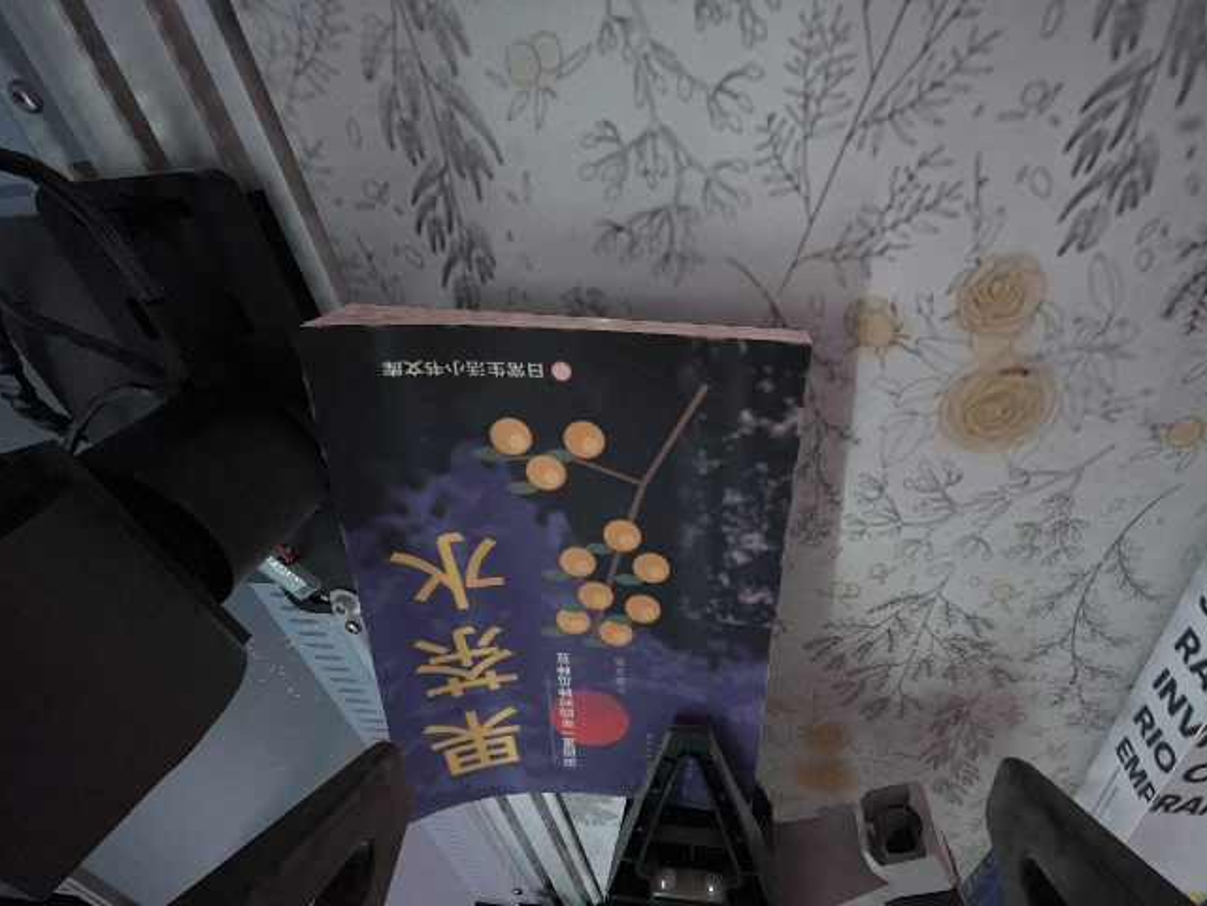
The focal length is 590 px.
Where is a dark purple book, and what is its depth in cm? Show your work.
Pixel: (521, 531)
Edge pixels: (349, 561), (780, 587)
Size in the image = sqrt((780 - 349)**2 + (587 - 561)**2) = 432 px
Actual size ~ 14.2 cm
Depth = focal length * actual size / size in the image = 590 * 14.2 / 432 = 19.4 cm
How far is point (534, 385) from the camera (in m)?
0.17
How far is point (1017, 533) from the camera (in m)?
0.24
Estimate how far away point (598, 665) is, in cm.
22.4
